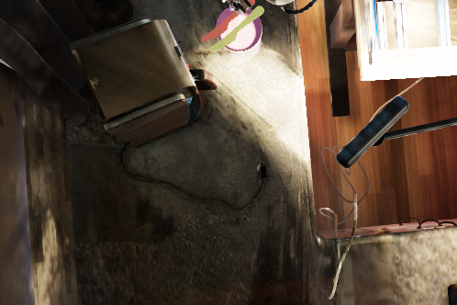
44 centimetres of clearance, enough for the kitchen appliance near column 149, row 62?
Yes.

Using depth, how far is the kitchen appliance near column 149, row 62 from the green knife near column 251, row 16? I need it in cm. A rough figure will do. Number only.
40

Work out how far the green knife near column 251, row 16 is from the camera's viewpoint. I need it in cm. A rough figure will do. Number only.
147

